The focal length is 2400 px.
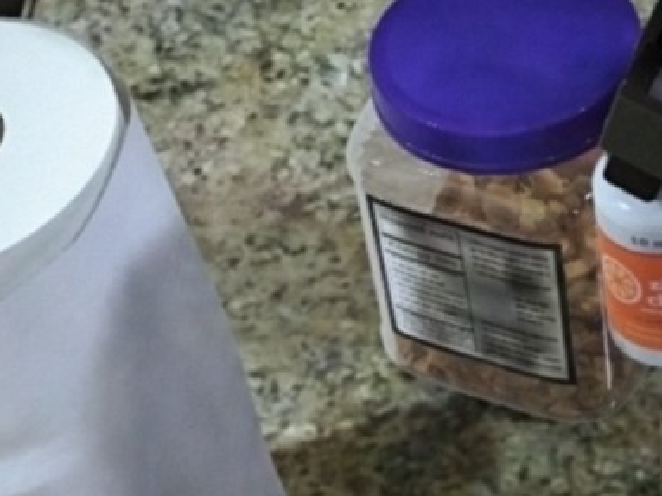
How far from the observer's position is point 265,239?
117.6 centimetres

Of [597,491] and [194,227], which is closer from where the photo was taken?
[597,491]

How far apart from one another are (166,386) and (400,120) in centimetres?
18.3

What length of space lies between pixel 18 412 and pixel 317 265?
0.357 meters

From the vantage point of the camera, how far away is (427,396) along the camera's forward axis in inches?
42.92

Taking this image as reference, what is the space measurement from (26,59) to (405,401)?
1.002 feet

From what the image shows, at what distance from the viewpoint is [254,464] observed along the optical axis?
918 millimetres

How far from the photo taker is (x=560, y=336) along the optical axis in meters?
1.017

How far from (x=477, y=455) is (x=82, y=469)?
10.75 inches

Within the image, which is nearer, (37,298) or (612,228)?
(37,298)

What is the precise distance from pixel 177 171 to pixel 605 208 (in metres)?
0.383

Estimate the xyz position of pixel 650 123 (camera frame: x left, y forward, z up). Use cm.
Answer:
(-10.3, 77.4, 4.0)

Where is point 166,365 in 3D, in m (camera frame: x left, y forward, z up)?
(0.058, 0.845, -0.041)

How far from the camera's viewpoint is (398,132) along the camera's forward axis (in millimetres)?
982

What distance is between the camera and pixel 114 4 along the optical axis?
1.322 meters

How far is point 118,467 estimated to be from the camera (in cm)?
84.3

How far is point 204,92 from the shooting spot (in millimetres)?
1259

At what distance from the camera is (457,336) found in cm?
105.0

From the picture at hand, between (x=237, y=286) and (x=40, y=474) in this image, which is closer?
(x=40, y=474)

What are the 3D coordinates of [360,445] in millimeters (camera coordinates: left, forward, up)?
(-13, 1076, -88)

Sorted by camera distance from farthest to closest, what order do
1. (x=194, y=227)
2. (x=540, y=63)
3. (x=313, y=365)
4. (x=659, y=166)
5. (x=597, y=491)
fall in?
(x=194, y=227), (x=313, y=365), (x=597, y=491), (x=540, y=63), (x=659, y=166)

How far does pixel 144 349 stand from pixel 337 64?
0.451 meters

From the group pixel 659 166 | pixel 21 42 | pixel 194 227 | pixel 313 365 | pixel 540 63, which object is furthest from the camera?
pixel 194 227
